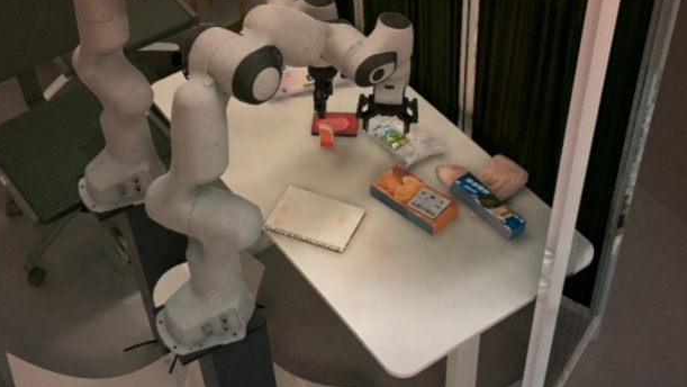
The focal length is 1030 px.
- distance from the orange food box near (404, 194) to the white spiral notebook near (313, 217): 0.8 feet.
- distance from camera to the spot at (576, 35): 8.0 feet.
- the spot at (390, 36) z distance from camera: 7.3 feet.
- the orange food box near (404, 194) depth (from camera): 8.3 feet.
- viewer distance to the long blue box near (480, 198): 8.2 feet.
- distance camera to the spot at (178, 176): 6.6 feet.
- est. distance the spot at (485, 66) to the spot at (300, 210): 2.0 feet.
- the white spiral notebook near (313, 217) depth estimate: 8.3 feet.
